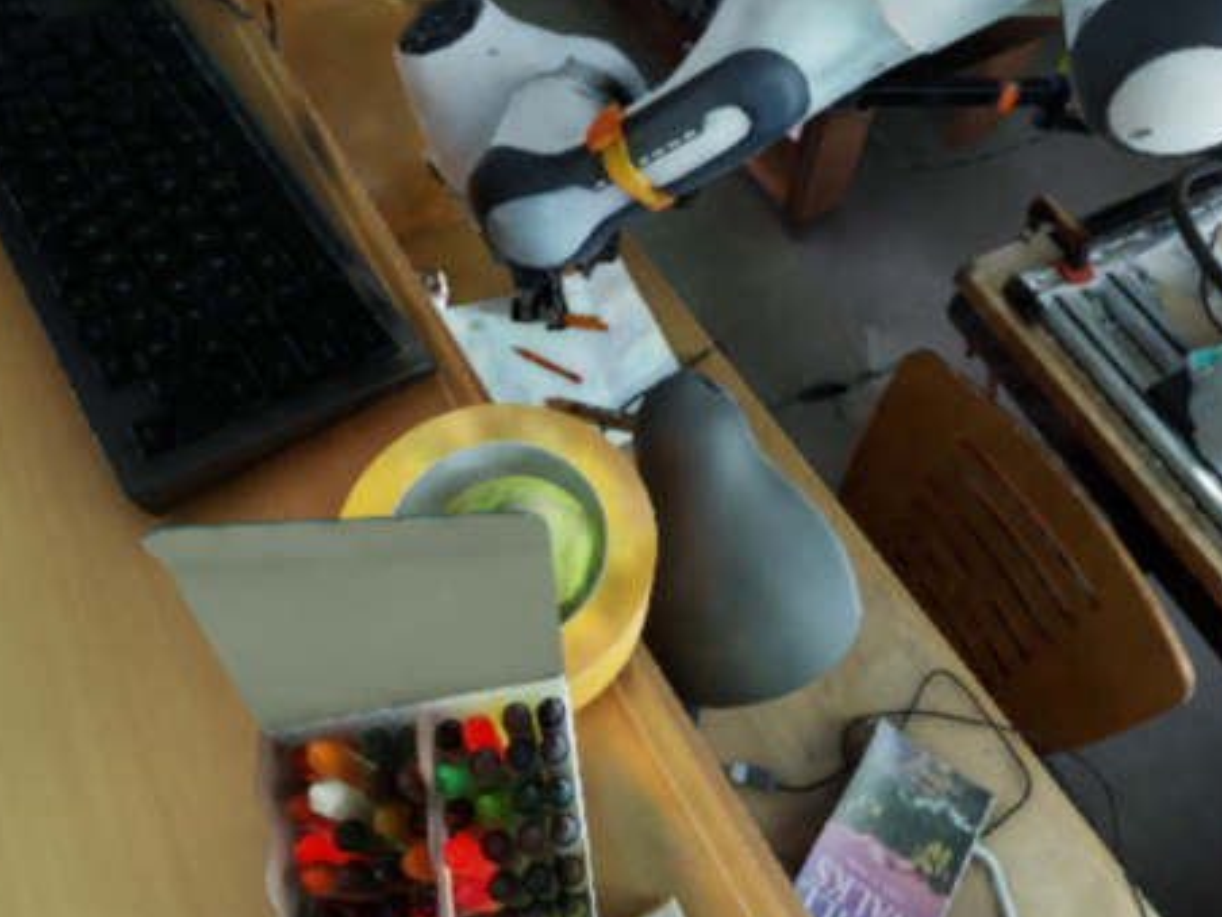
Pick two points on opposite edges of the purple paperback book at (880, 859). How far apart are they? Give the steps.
Physical span ~ 10.9 cm
Endpoints: (819, 828), (951, 896)
Span in pixels = sqrt((951 - 819)**2 + (896 - 828)**2) = 148 px
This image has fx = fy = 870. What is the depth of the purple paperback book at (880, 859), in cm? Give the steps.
Distance = focal length * physical span / span in pixels = 870 * 10.9 / 148 = 64.1 cm
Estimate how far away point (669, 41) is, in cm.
213.4
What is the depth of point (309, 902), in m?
0.222
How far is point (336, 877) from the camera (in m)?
0.216
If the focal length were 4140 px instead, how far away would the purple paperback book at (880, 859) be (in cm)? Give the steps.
Distance = focal length * physical span / span in pixels = 4140 * 10.9 / 148 = 304.9 cm
